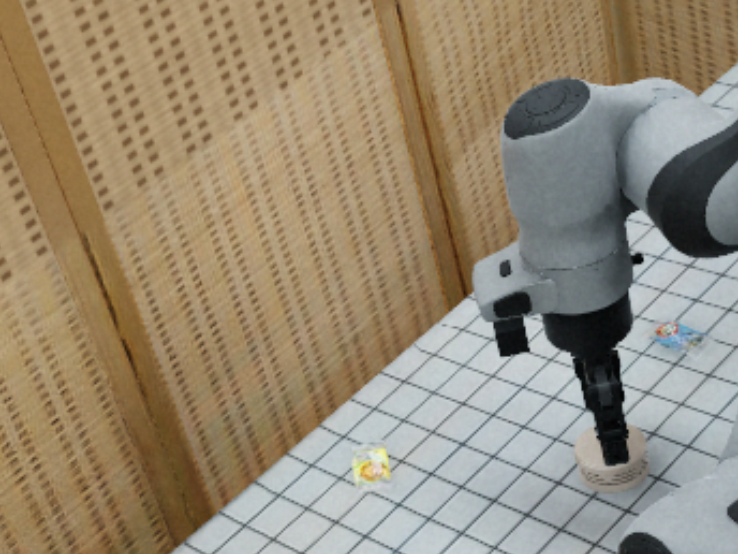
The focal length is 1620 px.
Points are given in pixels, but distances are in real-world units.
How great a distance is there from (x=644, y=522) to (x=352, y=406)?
1.857 ft

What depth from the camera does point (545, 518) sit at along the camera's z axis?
1448mm

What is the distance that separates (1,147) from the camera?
1599 millimetres

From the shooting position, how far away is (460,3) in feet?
6.720

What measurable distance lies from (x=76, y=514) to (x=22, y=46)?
0.533m

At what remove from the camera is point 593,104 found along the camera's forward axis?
1.257 m

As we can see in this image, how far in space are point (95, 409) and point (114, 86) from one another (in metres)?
0.357

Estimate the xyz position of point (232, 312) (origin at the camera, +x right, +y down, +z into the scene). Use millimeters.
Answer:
(-159, 41, 1880)

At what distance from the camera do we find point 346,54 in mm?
1902

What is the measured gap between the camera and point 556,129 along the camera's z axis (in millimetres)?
1244

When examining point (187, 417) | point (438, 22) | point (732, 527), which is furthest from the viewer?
point (438, 22)

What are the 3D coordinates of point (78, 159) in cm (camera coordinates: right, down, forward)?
(-30.0, -12.1, 166.5)

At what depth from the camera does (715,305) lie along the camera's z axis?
164.2 cm

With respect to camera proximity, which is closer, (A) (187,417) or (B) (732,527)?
(B) (732,527)

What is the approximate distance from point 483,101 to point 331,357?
398 mm

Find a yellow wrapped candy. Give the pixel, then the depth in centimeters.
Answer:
(372, 469), 154.5 centimeters

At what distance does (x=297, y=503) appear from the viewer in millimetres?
1541

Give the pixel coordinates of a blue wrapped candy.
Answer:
(661,333)
